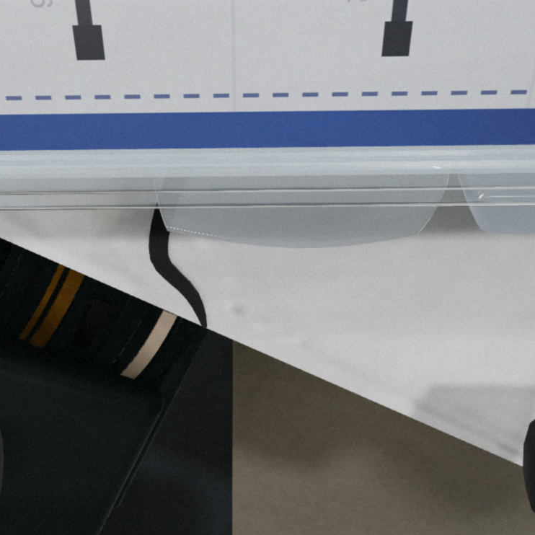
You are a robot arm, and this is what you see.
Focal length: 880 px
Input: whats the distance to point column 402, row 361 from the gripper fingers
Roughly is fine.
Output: about 1 inch
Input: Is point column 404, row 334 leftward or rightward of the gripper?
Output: right
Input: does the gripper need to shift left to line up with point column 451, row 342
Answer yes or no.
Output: no
